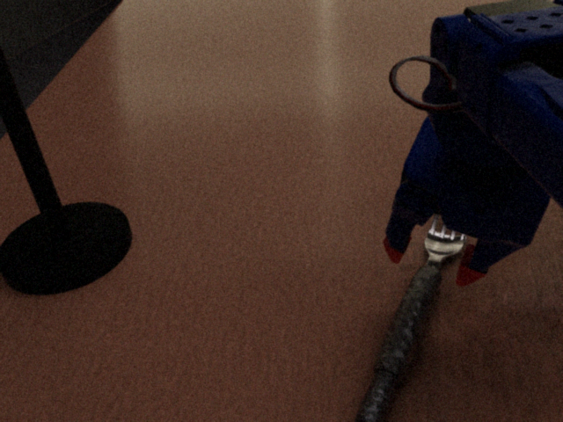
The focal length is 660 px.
Say how far the fork @ (405,335) is from the surface at (480,256). Measure in mm. 67
Camera distance of the fork @ (405,335)? Measure in mm. 377
From where this photo was taken, how far away is the surface at (554,175)? Measure in mm. 175
Say the depth of the surface at (507,37). Measure in mm. 202
the surface at (528,5) vs the surface at (12,105), which is further away surface at (12,105)
